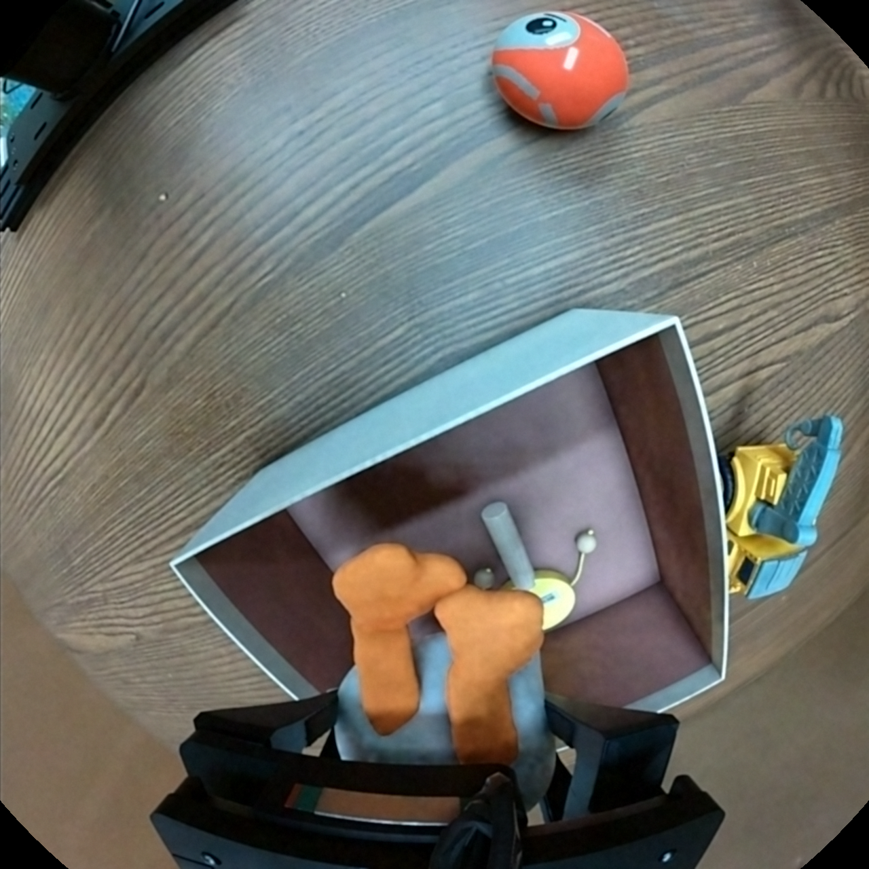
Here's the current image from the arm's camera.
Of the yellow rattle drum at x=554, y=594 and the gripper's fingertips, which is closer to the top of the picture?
the yellow rattle drum at x=554, y=594
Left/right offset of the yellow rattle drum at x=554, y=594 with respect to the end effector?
right 70 millimeters
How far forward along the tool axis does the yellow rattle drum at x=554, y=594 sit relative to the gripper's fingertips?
about 83 millimeters
